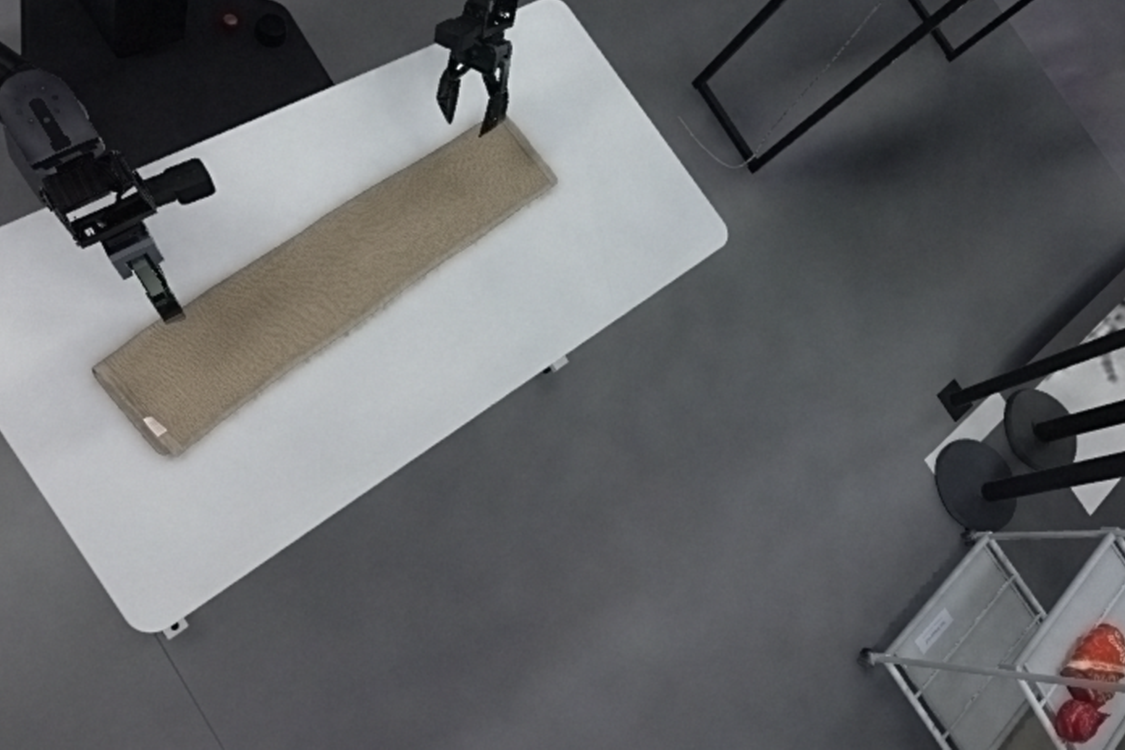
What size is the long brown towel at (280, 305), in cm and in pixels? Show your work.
Actual size ≈ 78.6 cm
Endpoints: (127, 416), (521, 132)
Size in pixels = √((521 − 127)² + (416 − 132)²) = 486 px
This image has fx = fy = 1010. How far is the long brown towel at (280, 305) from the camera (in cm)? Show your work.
Depth = focal length × actual size / size in pixels = 1010 × 78.6 / 486 = 163.3 cm
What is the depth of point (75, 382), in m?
1.382
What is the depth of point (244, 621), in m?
2.077
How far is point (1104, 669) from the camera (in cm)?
232.4
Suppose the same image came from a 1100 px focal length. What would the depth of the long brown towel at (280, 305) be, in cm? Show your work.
Depth = focal length × actual size / size in pixels = 1100 × 78.6 / 486 = 177.9 cm
